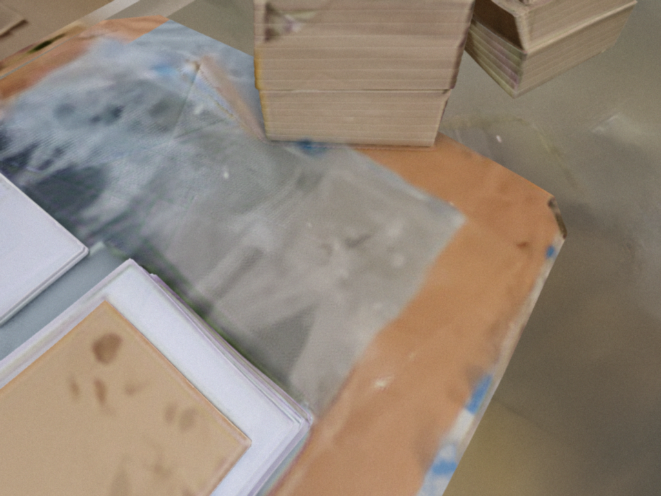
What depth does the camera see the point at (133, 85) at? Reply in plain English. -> From the look of it, the point at (133, 85) is 37.8 centimetres from the camera.
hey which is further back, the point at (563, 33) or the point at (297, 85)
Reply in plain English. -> For the point at (563, 33) versus the point at (297, 85), the deeper object is the point at (563, 33).
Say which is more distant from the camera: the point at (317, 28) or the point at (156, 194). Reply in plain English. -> Looking at the point at (317, 28) and the point at (156, 194), the one further back is the point at (156, 194).
